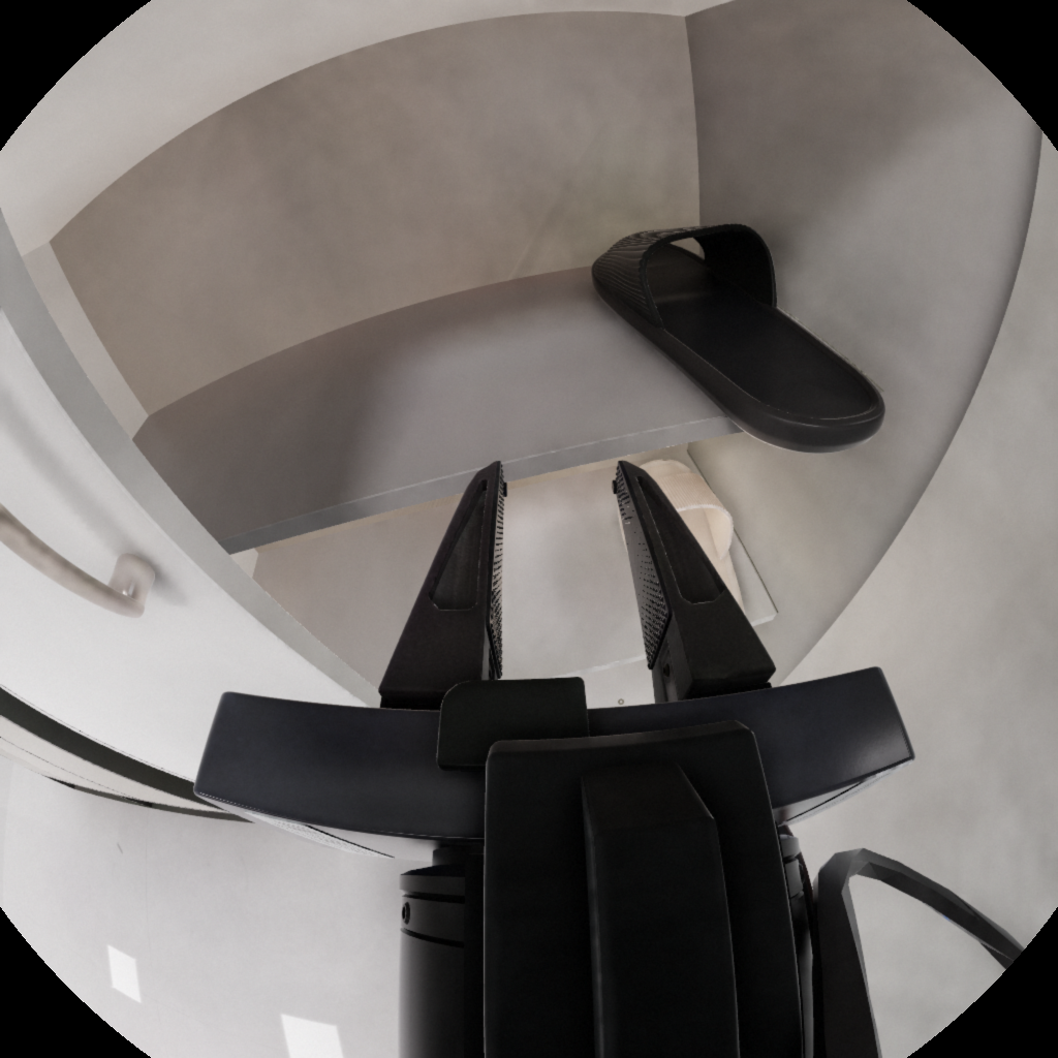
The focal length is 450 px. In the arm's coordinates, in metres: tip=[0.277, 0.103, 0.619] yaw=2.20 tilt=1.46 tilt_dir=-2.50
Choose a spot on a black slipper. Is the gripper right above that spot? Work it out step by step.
Black slipper: pixel (755, 374)
Where the gripper would land: (596, 773)
Error right in the picture ≈ 0.097 m
Error up in the picture ≈ 0.081 m
Picture right, in the arm's axes = (cos(yaw), sin(yaw)) = (cos(2.20), sin(2.20)) = (-0.589, 0.808)
Picture up, in the arm's axes = (-sin(yaw), cos(yaw)) = (-0.808, -0.589)
Move = error right × picture right + error up × picture up = 0.097 × (-0.589, 0.808) + 0.081 × (-0.808, -0.589) = (-0.123, 0.031) m
New position = tip + move = (0.277, 0.103) + (-0.123, 0.031) = (0.154, 0.134) m
Length of the move = √((-0.123)² + 0.031²) = 0.127 m
Lined up (within 0.02 m)? 0.127 ≥ 0.02, so no
